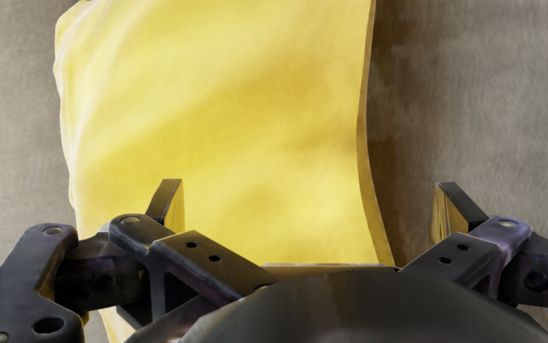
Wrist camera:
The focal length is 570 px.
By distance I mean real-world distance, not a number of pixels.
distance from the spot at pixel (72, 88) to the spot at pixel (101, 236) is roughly 24.4 cm
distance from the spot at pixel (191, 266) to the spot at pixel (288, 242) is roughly 12.6 cm
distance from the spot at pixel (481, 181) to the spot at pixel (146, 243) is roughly 18.6 cm
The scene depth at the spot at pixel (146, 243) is 13.9 cm.
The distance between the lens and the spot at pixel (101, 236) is 15.7 cm.
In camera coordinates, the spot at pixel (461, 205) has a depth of 17.2 cm.
